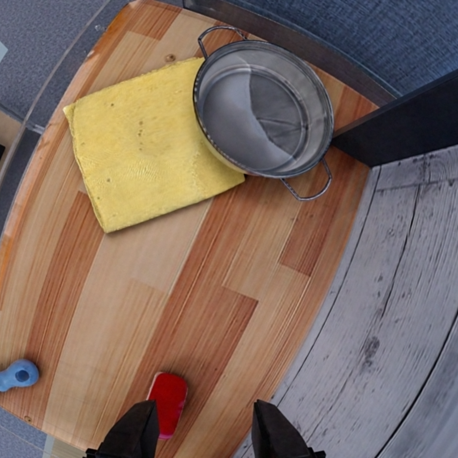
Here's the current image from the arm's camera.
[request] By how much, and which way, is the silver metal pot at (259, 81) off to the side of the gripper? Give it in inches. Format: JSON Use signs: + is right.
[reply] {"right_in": 1.5}
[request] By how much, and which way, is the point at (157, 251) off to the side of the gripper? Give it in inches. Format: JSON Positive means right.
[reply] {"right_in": -1.4}
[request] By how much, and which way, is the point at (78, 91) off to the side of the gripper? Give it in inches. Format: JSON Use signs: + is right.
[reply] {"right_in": -4.0}
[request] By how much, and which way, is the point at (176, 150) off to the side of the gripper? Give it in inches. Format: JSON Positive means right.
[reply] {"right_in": -0.8}
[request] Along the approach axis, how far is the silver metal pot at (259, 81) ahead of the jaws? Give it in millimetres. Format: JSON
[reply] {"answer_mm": 62}
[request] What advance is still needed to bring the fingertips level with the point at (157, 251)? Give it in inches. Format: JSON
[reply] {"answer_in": 2.6}
